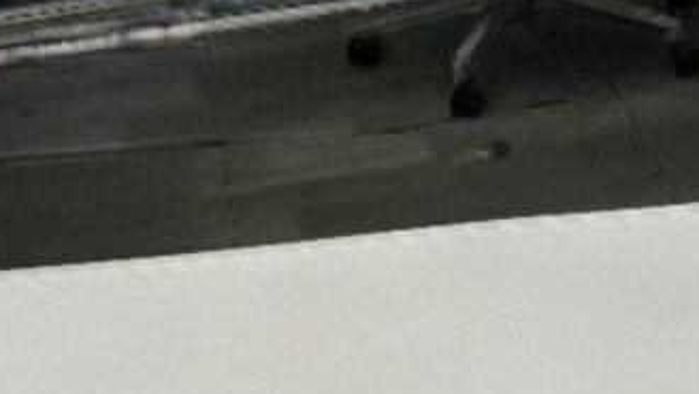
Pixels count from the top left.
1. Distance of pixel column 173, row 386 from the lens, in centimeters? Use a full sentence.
From the lens, pixel column 173, row 386 is about 54.7 cm away.
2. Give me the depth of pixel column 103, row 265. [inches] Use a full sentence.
In camera coordinates, pixel column 103, row 265 has a depth of 24.7 in.
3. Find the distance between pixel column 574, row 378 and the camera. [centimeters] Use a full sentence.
In this image, the depth of pixel column 574, row 378 is roughly 52.1 cm.
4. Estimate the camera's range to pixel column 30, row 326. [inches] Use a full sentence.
The z-distance from the camera to pixel column 30, row 326 is 23.5 in.
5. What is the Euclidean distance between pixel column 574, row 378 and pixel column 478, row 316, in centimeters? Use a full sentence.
In the real scene, pixel column 574, row 378 and pixel column 478, row 316 are separated by 4.5 cm, point to point.
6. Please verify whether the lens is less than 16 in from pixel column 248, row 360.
no
